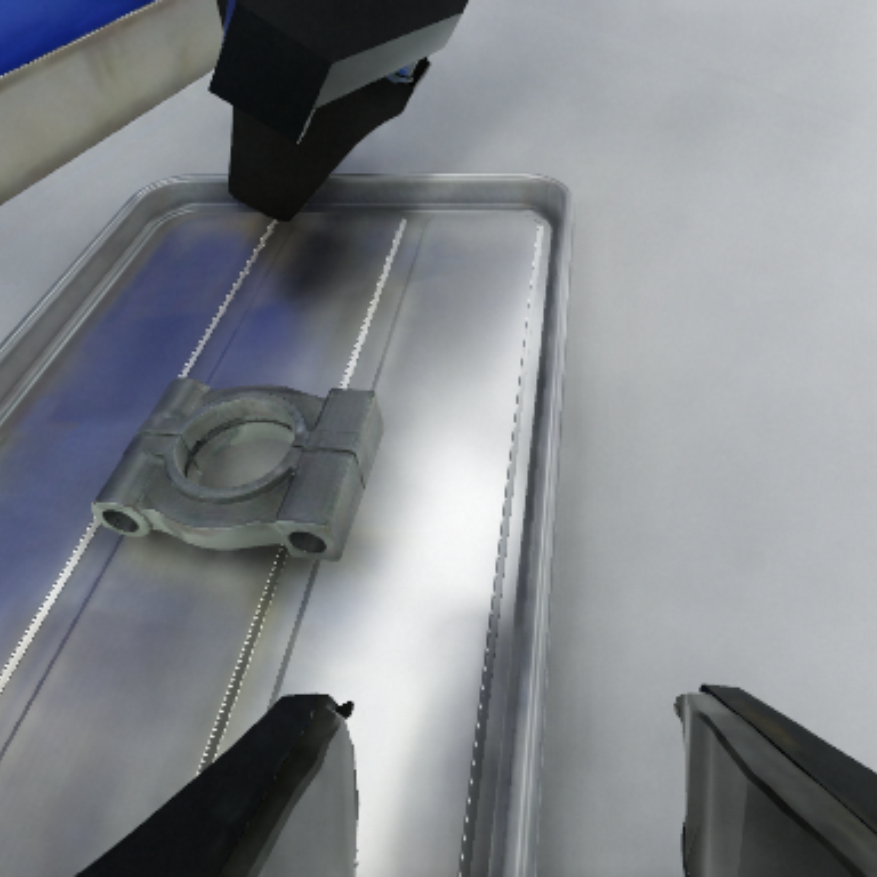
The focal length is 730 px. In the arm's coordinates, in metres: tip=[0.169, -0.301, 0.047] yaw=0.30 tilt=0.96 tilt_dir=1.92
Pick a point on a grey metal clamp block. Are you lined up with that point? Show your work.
Grey metal clamp block: pixel (176, 448)
Where the gripper would land if lowered straight down: (515, 844)
Error right in the picture ≈ -0.067 m
Error up in the picture ≈ 0.075 m
Picture right, in the arm's axes = (cos(yaw), sin(yaw)) = (cos(0.30), sin(0.30)) = (0.955, 0.296)
Picture up, in the arm's axes = (-sin(yaw), cos(yaw)) = (-0.296, 0.955)
Move = error right × picture right + error up × picture up = -0.067 × (0.955, 0.296) + 0.075 × (-0.296, 0.955) = (-0.086, 0.052) m
Goal = tip + move = (0.169, -0.301) + (-0.086, 0.052) = (0.083, -0.249) m
Length of the move = √((-0.086)² + 0.052²) = 0.100 m
Lined up (within 0.02 m)? 0.100 ≥ 0.02, so no
